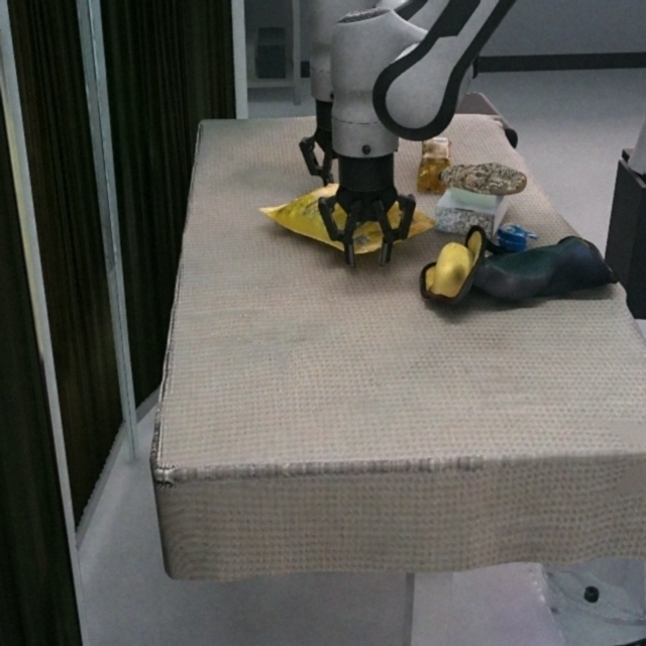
- What distance separates the point at (133, 283) from the camera? No need to be exact.
- approx. 85 inches
- what depth is the point at (635, 457) at
No need to be exact.
- approx. 42 inches
- Distance of the point at (256, 357) from the lens? No need to be exact.
- approx. 48 inches
- Where along the depth axis is the point at (431, 388), counting from the camera? No need to be exact.
- approx. 46 inches
- Guess how far the point at (447, 81) is from the lens. No need to be exact.
- approx. 46 inches
- Identify whichever of the point at (93, 109) and the point at (246, 387) lies farther from the camera.
- the point at (93, 109)
- I'd like to know the distance between the point at (431, 388) and the point at (635, 457). No need to be exact.
- approx. 9 inches
